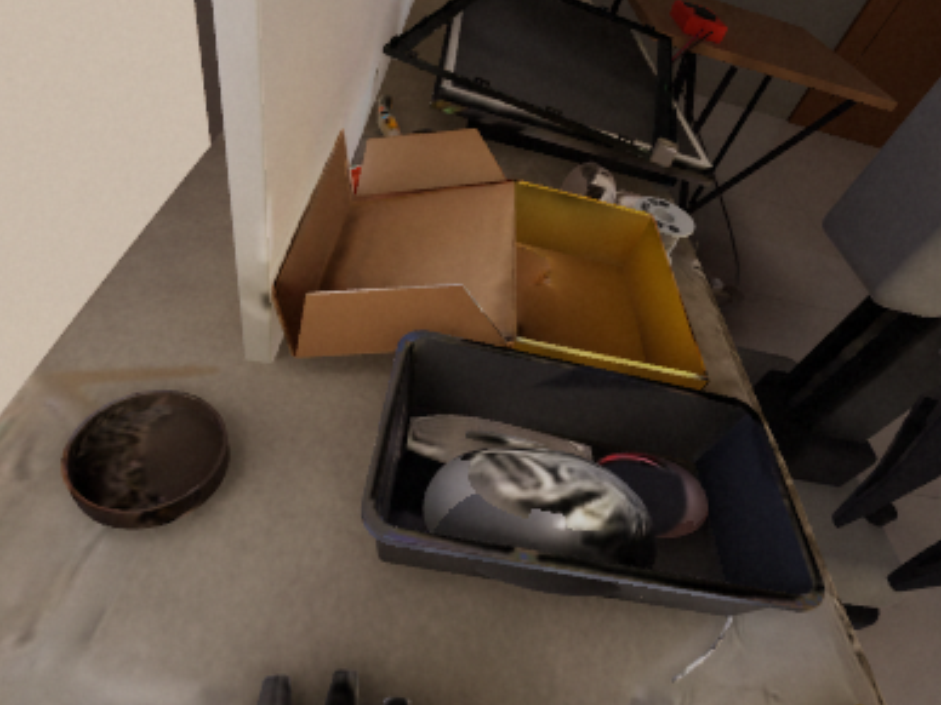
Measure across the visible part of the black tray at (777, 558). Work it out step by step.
Physical span: about 20.7 cm
Edge pixels: (376, 441), (797, 511)
Apparent span = sqrt((797 - 376)^2 + (511 - 441)^2) = 427 px
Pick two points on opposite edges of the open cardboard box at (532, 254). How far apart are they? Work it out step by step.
Physical span: about 26.5 cm
Edge pixels: (293, 236), (669, 265)
Apparent span = sqrt((669 - 293)^2 + (265 - 236)^2) = 377 px
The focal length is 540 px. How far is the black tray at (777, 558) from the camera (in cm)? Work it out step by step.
Depth = focal length * physical span / apparent span = 540 * 20.7 / 427 = 26.2 cm
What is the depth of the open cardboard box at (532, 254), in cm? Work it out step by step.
Depth = focal length * physical span / apparent span = 540 * 26.5 / 377 = 38.0 cm
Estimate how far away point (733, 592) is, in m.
0.226
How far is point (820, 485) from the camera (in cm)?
85.3
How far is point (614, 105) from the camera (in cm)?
59.3
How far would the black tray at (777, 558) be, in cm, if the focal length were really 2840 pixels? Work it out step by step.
Depth = focal length * physical span / apparent span = 2840 * 20.7 / 427 = 137.7 cm
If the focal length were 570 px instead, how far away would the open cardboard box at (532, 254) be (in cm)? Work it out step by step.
Depth = focal length * physical span / apparent span = 570 * 26.5 / 377 = 40.1 cm
